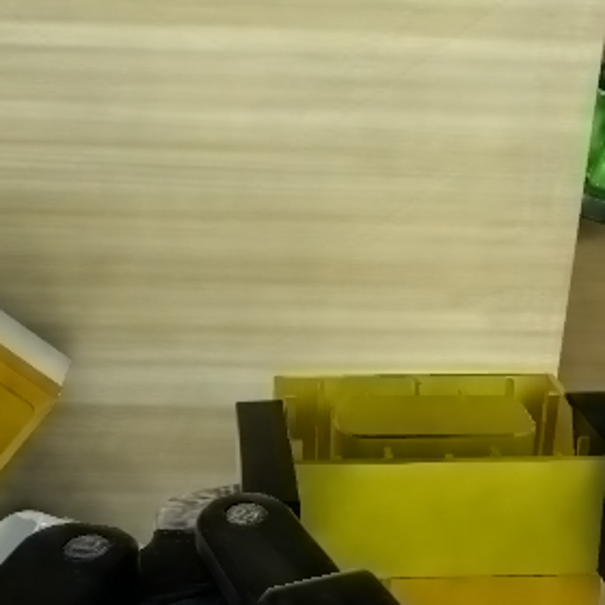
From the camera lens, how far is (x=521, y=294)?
0.968 ft

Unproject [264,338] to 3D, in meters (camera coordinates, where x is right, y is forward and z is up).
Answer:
(-0.011, 0.294, -0.010)

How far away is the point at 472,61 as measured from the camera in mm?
273

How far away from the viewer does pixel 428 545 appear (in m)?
0.149

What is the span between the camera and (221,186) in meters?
0.279

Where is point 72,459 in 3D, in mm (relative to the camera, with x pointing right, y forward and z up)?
(-68, 301, -46)

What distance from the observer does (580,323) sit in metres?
0.447

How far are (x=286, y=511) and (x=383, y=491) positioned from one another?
2.8cm

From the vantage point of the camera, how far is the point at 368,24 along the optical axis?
10.55 inches

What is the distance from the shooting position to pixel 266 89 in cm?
27.1

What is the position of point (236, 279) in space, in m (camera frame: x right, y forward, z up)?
(-0.018, 0.287, 0.006)

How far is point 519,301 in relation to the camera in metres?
0.296

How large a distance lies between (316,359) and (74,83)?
0.101 metres

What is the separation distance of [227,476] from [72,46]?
13.0 cm

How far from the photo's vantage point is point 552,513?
5.85 inches
